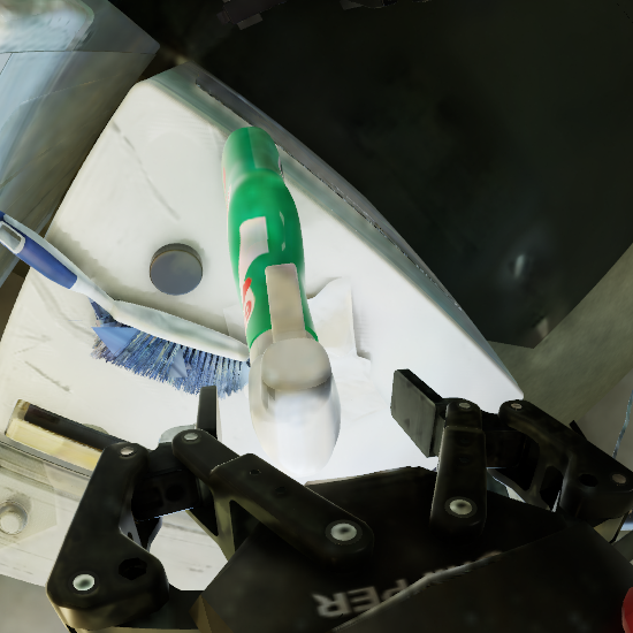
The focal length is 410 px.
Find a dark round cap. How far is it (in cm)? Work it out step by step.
Position in the image: (172, 264)
Endpoints: (149, 269), (202, 269)
Apparent size = 202 - 149 = 53 px
True size ~ 4.9 cm
Depth = focal length * true size / apparent size = 410 * 4.9 / 53 = 37.9 cm
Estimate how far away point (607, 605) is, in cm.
2.6
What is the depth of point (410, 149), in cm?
126.8
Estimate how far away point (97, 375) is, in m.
0.450
